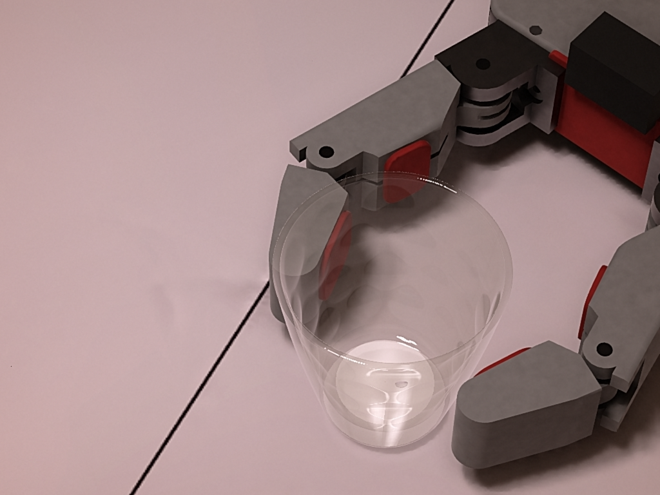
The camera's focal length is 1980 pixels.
For the clear cup, the width is 8 centimeters.
Along the camera's viewing axis, the clear cup is 76 centimeters out.
